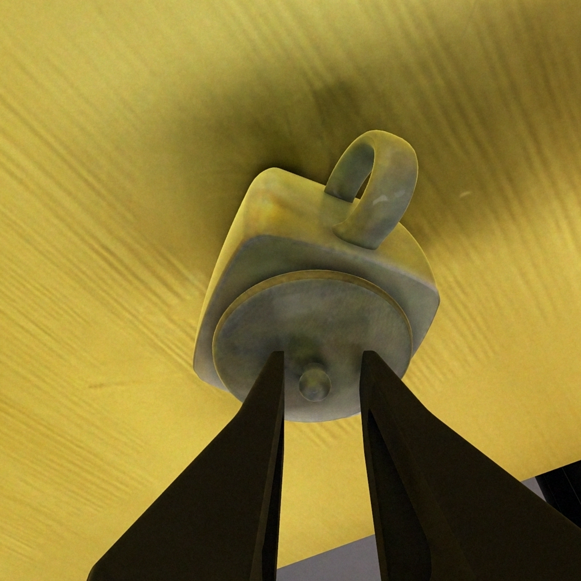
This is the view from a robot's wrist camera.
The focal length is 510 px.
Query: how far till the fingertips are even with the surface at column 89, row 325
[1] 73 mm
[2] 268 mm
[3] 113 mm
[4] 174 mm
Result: 1
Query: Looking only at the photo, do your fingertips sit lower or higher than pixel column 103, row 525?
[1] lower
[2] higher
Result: 2
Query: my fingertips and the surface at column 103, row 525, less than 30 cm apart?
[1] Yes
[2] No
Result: 1
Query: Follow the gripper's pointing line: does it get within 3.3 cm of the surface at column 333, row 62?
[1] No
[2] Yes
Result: 1
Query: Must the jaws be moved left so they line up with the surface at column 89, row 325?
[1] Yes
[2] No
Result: 1
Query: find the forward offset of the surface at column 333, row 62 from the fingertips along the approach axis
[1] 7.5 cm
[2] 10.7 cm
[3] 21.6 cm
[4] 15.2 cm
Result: 1
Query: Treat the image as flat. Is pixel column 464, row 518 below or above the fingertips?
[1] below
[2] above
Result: 1
